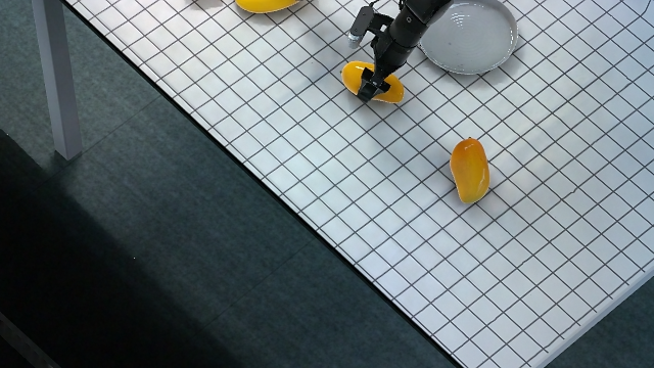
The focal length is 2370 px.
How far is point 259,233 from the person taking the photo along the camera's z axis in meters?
4.99

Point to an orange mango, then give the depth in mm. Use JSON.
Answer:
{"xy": [465, 165], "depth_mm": 4111}

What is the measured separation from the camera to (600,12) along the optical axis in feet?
14.32

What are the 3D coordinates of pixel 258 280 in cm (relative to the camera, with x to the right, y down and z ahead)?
(-14.3, 20.0, 492.0)

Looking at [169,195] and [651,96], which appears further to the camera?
[169,195]

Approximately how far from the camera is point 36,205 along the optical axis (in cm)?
502.1

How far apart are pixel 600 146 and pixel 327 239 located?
1.711 ft

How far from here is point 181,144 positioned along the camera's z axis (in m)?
5.11

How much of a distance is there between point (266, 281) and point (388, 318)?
26.8cm

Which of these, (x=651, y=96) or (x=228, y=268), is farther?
(x=228, y=268)

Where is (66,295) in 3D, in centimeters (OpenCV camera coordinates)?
(-53.7, 23.1, 489.8)

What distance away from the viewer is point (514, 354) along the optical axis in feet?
13.00

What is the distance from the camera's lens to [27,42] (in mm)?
5264

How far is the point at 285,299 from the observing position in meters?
4.90

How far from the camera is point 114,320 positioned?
4865 millimetres

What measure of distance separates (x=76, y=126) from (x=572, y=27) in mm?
1199

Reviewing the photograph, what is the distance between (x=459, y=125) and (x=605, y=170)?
0.27 m
